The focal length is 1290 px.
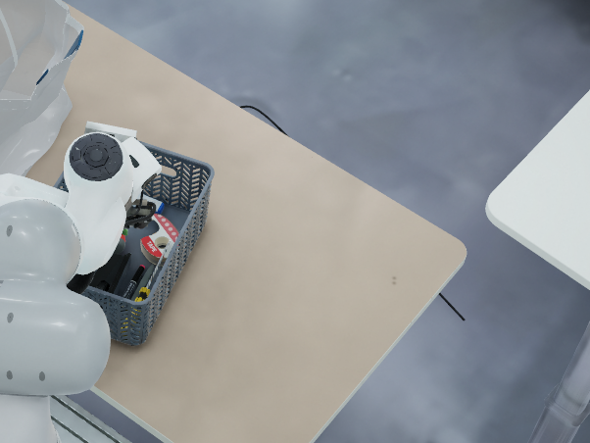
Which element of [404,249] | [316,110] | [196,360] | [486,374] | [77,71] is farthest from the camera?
[316,110]

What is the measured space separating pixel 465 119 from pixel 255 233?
160.2 centimetres

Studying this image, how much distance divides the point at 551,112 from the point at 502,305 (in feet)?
2.365

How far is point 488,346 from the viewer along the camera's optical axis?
3118 mm

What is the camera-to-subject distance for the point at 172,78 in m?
2.335

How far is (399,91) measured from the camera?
364.5cm

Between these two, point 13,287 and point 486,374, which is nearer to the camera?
point 13,287

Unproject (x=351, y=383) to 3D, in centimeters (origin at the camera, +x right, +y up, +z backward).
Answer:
(8.6, -24.7, -196.0)

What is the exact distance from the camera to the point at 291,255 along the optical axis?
210.6 centimetres

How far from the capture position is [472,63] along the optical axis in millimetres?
3751

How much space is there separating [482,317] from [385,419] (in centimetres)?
39.9

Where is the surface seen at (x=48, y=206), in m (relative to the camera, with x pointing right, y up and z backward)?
(-0.268, 0.016, -1.401)

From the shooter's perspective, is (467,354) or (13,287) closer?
(13,287)

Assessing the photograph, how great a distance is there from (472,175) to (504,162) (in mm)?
109

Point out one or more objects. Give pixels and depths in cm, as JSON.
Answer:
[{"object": "white shopping bag", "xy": [0, 69], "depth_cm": 218.5}]

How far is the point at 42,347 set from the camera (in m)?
1.259

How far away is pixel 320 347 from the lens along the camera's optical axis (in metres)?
1.996

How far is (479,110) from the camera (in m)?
3.630
